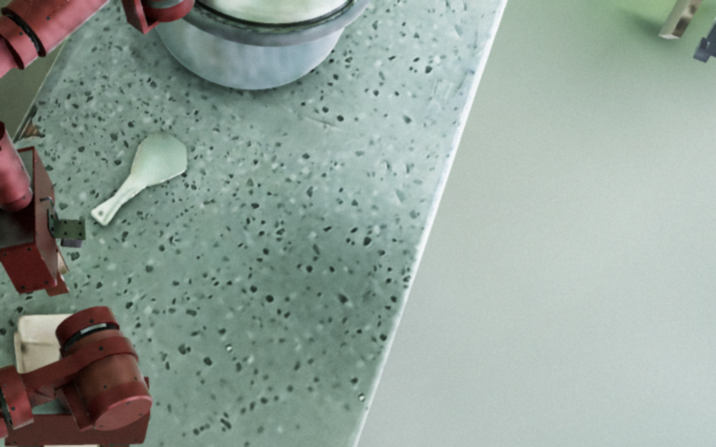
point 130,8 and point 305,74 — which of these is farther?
point 305,74

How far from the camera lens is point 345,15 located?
2.121 metres

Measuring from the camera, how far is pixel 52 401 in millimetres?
1748

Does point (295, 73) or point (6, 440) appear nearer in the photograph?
point (6, 440)

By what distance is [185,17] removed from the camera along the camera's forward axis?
6.846 ft

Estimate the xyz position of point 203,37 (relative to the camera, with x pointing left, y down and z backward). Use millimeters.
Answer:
(188, -226, -2144)

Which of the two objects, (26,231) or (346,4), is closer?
(26,231)

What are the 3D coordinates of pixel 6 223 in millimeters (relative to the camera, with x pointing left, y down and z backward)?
(371, 0, -1857)

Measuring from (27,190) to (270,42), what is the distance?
385 millimetres

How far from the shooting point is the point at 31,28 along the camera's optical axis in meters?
1.791

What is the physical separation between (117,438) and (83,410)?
0.702 feet

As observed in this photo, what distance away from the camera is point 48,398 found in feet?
5.287

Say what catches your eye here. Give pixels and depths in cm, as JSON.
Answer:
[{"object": "rice cooker pot", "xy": [241, 62], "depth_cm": 216.6}, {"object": "white rice paddle", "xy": [158, 160], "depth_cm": 216.0}]

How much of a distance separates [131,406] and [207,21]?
2.074 ft

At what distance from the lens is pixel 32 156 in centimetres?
191.0

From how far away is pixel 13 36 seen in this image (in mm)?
1787

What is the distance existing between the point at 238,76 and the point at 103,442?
1.878 feet

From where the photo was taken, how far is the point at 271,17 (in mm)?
2087
